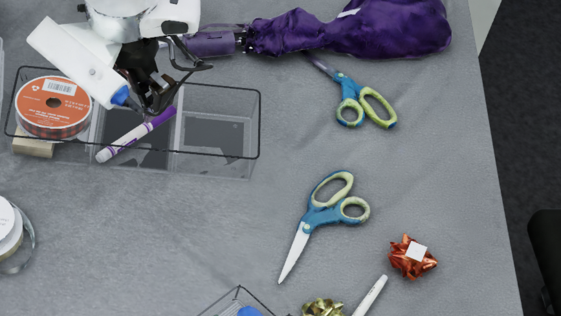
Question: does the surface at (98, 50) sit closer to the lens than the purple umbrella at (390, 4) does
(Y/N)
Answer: Y

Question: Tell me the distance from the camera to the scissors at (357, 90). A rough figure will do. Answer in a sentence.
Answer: From the viewpoint of this photo, the scissors at (357, 90) are 5 feet away.

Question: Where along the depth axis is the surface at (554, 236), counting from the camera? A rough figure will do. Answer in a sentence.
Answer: Looking through the camera, the surface at (554, 236) is about 6 feet away.

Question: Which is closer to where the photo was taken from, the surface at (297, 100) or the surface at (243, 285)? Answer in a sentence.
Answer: In this photo, of the surface at (297, 100) and the surface at (243, 285), the one closer to the camera is the surface at (243, 285).

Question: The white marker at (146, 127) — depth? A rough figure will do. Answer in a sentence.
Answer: The white marker at (146, 127) lies at roughly 5 feet from the camera.

